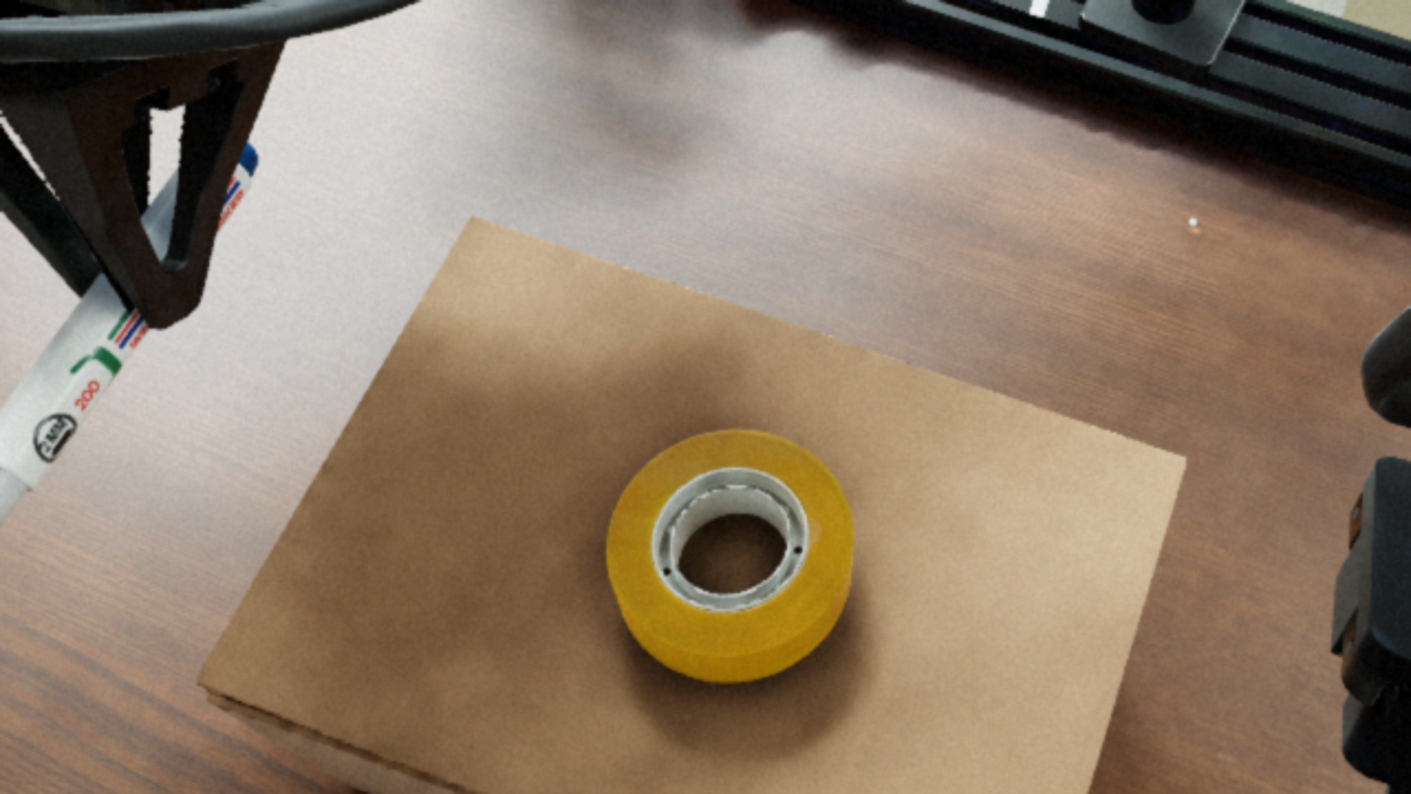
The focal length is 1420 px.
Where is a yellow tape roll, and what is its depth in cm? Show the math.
Location: (708, 462)
Edge pixels: (729, 430), (729, 681)
Apparent size = 681 − 430 = 251 px
Actual size ≈ 5.7 cm
Depth = focal length × actual size ÷ apparent size = 1420 × 5.7 ÷ 251 = 32.2 cm
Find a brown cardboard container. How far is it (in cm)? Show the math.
Location: (490, 640)
Edge pixels: (315, 476), (1101, 744)
Apparent size = √((1101 − 315)² + (744 − 476)²) = 830 px
Actual size ≈ 19.4 cm
Depth = focal length × actual size ÷ apparent size = 1420 × 19.4 ÷ 830 = 33.2 cm
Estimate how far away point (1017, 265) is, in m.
0.496
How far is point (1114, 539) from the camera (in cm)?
33.8
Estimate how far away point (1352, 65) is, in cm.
51.4
